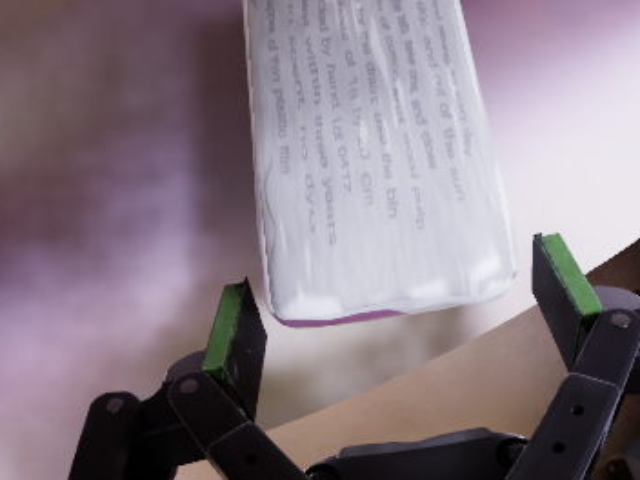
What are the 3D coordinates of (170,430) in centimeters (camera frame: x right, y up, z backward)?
(-3.5, -4.6, -11.3)

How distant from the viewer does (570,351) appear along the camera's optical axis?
12.1 centimetres

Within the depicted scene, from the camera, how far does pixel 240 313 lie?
0.142 metres

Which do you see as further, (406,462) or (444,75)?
(444,75)

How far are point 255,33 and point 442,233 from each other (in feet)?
0.234

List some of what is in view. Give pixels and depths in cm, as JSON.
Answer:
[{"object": "pack", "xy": [393, 190], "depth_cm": 11.5}]

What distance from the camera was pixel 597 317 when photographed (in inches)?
4.30

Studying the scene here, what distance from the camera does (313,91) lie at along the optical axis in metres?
0.122

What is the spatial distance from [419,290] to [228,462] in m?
0.055

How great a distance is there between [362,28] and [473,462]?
10.4 centimetres

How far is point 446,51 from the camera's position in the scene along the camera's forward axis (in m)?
0.118

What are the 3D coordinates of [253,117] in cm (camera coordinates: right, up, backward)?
(-1.7, 3.1, -12.6)

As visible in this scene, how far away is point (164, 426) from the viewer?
11.3cm

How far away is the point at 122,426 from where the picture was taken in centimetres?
10.7

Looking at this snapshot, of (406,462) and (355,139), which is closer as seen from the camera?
(406,462)

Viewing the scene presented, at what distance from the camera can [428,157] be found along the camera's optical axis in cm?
11.5

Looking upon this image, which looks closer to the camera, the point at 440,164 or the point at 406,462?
the point at 406,462
